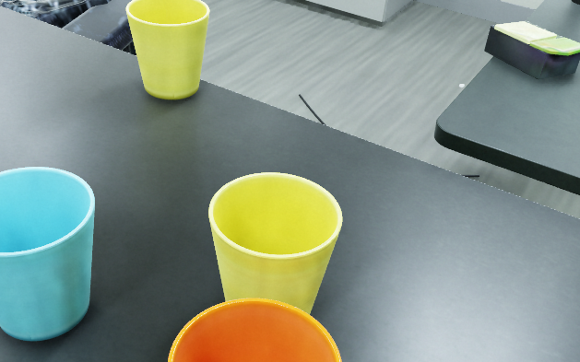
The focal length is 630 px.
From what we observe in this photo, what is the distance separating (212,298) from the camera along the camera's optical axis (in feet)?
1.378

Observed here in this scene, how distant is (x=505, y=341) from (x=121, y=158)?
33.7 centimetres

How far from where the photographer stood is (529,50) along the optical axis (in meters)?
0.682

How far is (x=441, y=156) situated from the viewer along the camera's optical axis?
1.928 metres

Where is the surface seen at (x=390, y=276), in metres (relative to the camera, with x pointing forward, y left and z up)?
(0.451, -0.072, -0.069)

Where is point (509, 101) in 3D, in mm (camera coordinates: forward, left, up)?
(640, -224, 81)

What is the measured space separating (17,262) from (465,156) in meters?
1.755

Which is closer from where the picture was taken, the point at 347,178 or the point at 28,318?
the point at 28,318

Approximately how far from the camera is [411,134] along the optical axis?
2018mm

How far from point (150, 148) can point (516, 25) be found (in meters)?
0.436

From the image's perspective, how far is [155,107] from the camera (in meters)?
0.612

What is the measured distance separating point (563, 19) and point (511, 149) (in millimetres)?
373

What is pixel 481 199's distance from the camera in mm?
535

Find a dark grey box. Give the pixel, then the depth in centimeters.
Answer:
(566, 65), 69.1 centimeters

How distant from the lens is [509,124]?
602 mm

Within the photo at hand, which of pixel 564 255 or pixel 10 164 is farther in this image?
pixel 10 164

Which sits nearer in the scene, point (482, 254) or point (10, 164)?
point (482, 254)

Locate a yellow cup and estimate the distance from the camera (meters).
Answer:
[283, 215], 0.411 meters

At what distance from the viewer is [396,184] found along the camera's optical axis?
0.542 metres
